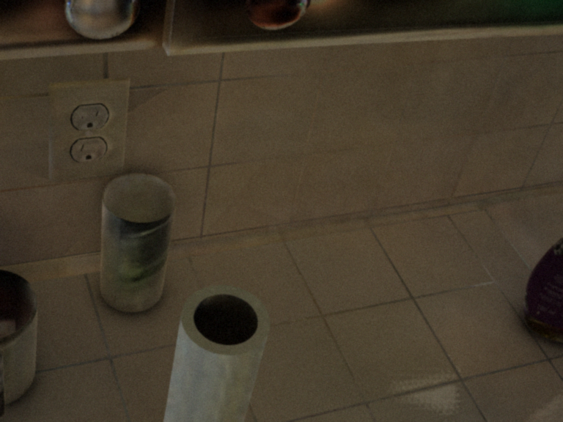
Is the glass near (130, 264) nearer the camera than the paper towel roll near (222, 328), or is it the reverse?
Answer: paper towel roll
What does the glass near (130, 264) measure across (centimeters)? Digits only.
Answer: 6.6
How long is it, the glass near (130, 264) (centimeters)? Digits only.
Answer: 14.6
